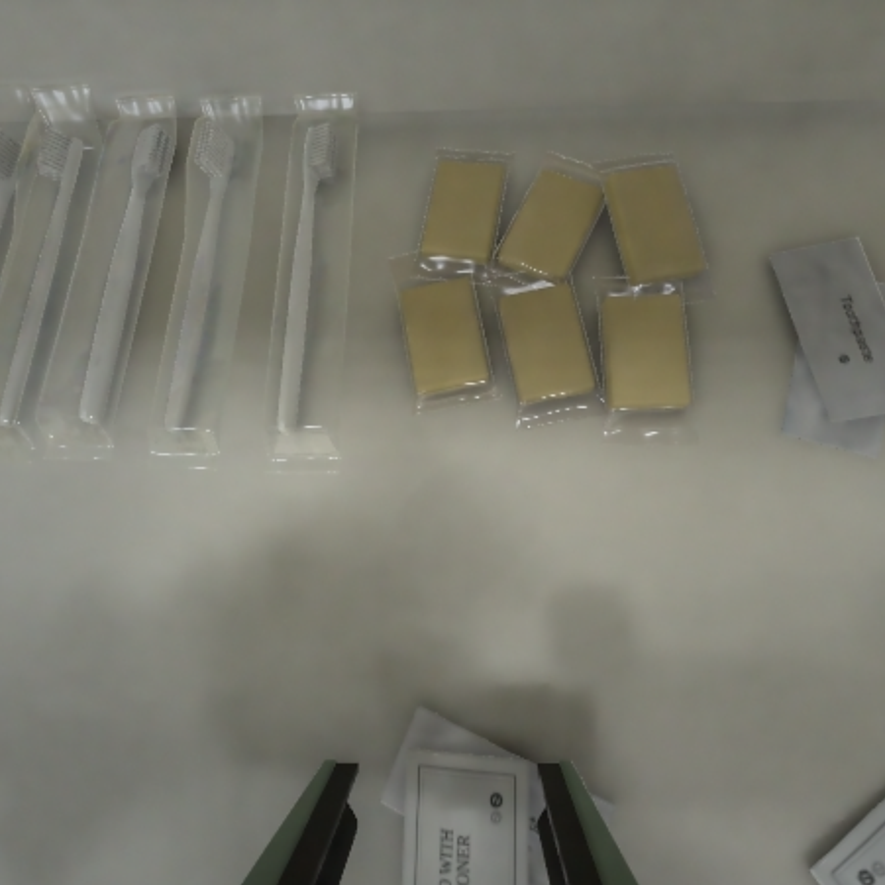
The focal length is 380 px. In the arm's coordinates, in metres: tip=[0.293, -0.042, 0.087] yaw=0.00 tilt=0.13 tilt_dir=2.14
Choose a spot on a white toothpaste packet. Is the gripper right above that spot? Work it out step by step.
White toothpaste packet: pixel (803, 397)
Spot straight below the gripper: (451, 762)
Offset right in the image ~ 0.153 m
Offset up in the image ~ 0.146 m
Image right, in the arm's axes = (cos(yaw), sin(yaw)) = (cos(0.00), sin(0.00)) = (1.000, 0.000)
Image up, in the arm's axes = (-sin(yaw), cos(yaw)) = (0.000, 1.000)
Move = offset right * image right + offset up * image up = 0.153 * (1.000, 0.000) + 0.146 * (0.000, 1.000) = (0.153, 0.146) m
Target = tip + move = (0.293, -0.042) + (0.153, 0.146) = (0.446, 0.104) m
Distance to move = sqrt(0.153**2 + 0.146**2) = 0.211 m
Lined up (within 0.02 m)? 0.211 >= 0.02, so no
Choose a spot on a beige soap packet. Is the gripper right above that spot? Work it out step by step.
Beige soap packet: pixel (640, 413)
Spot straight below the gripper: (451, 762)
Offset right in the image ~ 0.080 m
Offset up in the image ~ 0.137 m
Image right, in the arm's axes = (cos(yaw), sin(yaw)) = (cos(0.00), sin(0.00)) = (1.000, 0.000)
Image up, in the arm's axes = (-sin(yaw), cos(yaw)) = (0.000, 1.000)
Move = offset right * image right + offset up * image up = 0.080 * (1.000, 0.000) + 0.137 * (0.000, 1.000) = (0.080, 0.137) m
Target = tip + move = (0.293, -0.042) + (0.080, 0.137) = (0.373, 0.095) m
Distance to move = sqrt(0.080**2 + 0.137**2) = 0.159 m
Lined up (within 0.02 m)? 0.159 >= 0.02, so no
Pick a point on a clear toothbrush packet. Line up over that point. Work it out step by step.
Clear toothbrush packet: pixel (309, 409)
Spot straight below the gripper: (451, 762)
Offset right in the image ~ -0.065 m
Offset up in the image ~ 0.141 m
Image right, in the arm's axes = (cos(yaw), sin(yaw)) = (cos(0.00), sin(0.00)) = (1.000, 0.000)
Image up, in the arm's axes = (-sin(yaw), cos(yaw)) = (0.000, 1.000)
Move = offset right * image right + offset up * image up = -0.065 * (1.000, 0.000) + 0.141 * (0.000, 1.000) = (-0.065, 0.141) m
Target = tip + move = (0.293, -0.042) + (-0.065, 0.141) = (0.228, 0.099) m
Distance to move = sqrt((-0.065)**2 + 0.141**2) = 0.155 m
Already lined up (within 0.02 m)? 0.155 >= 0.02, so no
